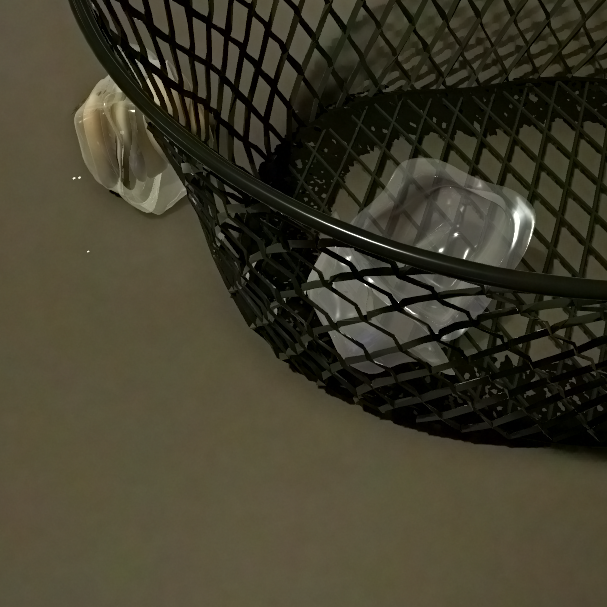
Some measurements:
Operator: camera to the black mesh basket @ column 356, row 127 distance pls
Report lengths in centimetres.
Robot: approx. 27.6 cm
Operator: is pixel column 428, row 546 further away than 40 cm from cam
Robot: no
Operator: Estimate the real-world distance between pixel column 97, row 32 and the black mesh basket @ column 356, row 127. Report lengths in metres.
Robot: approx. 0.141 m
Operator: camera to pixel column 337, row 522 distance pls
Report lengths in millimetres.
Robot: approx. 212 mm
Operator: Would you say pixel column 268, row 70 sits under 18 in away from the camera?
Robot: yes
